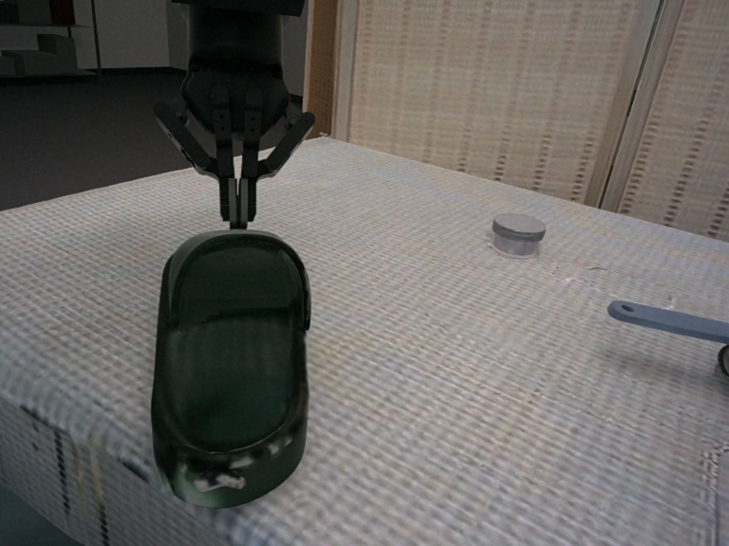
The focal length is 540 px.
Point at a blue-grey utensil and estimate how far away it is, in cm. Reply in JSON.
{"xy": [633, 314], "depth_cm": 42.1}
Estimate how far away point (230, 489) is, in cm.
27.4
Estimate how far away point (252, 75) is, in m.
0.428
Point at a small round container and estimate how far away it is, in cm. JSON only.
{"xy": [506, 247], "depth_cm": 61.9}
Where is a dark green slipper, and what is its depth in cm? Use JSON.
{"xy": [202, 397], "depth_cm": 31.6}
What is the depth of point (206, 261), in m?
0.476
